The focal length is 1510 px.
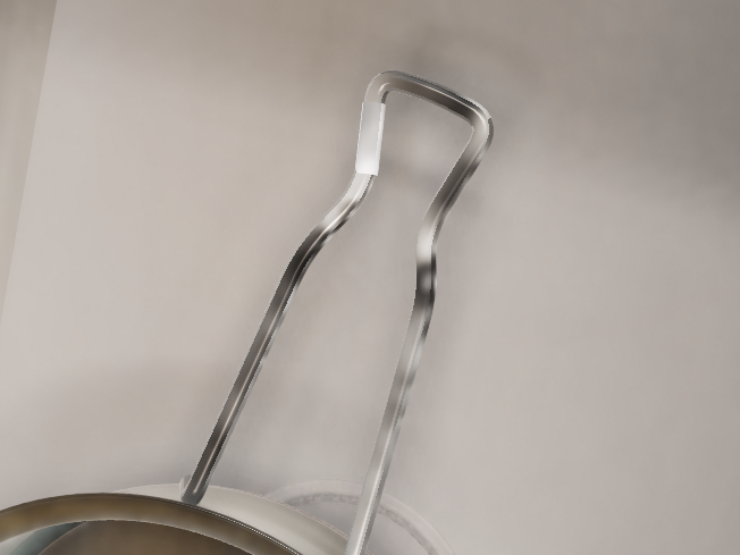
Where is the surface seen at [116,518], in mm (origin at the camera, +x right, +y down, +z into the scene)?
(-33, 31, 194)

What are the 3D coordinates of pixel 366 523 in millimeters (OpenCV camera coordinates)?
(0, 31, 191)

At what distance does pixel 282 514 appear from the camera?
0.21m

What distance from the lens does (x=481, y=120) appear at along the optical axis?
187 millimetres

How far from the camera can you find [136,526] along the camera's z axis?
0.22 metres

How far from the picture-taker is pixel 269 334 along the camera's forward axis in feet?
0.64

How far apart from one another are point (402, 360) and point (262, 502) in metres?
0.04

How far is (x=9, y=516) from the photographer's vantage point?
0.20 meters

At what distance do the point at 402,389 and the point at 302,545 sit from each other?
2.7cm

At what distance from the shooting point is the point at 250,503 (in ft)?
0.68

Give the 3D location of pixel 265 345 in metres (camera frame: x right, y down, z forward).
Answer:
(-0.014, 0.009, 0.194)

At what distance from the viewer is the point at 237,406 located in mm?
196

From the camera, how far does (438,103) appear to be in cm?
18.8

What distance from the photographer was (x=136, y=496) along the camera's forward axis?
0.627ft
